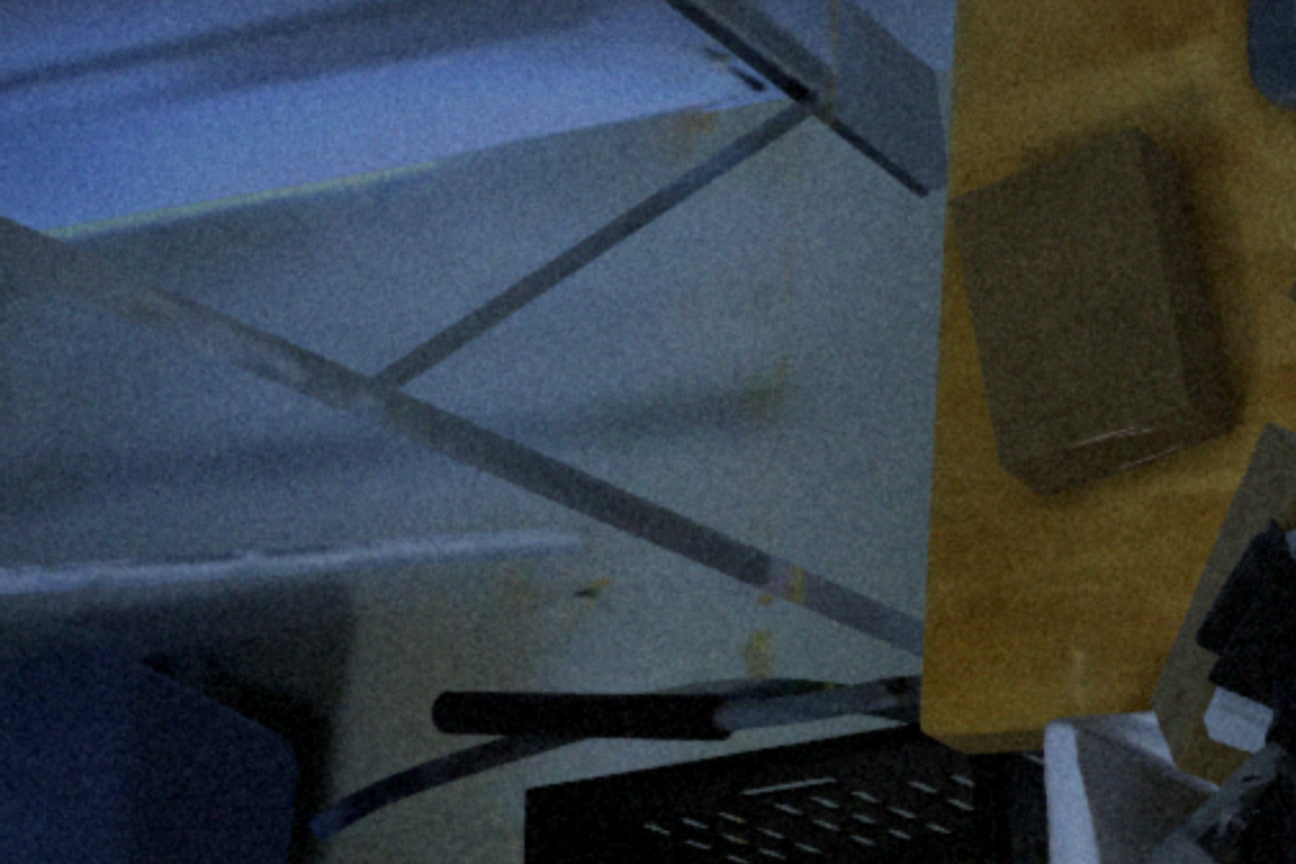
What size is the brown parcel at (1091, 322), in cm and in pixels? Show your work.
True span ≈ 20.0 cm
Endpoints: (1057, 157), (1123, 472)
Apparent span = √((1123 - 1057)² + (472 - 157)²) = 322 px
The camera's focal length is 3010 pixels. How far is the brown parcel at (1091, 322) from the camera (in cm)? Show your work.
Distance from the camera = focal length × true span / apparent span = 3010 × 20.0 / 322 = 187.0 cm
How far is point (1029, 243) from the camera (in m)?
1.844
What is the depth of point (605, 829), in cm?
212.9
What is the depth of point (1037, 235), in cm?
184.3
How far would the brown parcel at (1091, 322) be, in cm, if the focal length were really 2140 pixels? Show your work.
Distance from the camera = focal length × true span / apparent span = 2140 × 20.0 / 322 = 132.9 cm
